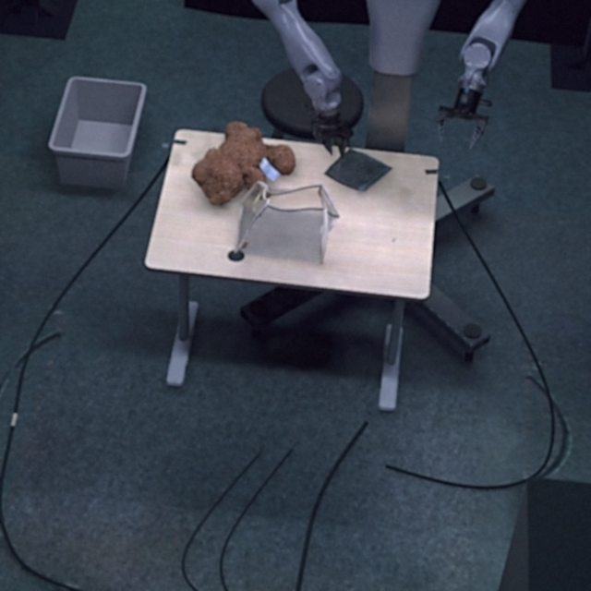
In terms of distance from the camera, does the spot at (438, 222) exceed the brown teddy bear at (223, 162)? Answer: yes
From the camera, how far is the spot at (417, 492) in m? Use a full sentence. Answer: By my estimate, the spot at (417, 492) is 4.73 metres from the camera.
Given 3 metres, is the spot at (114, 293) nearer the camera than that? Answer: no
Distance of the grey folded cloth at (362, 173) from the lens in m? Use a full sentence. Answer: The camera is separated from the grey folded cloth at (362, 173) by 4.77 metres.
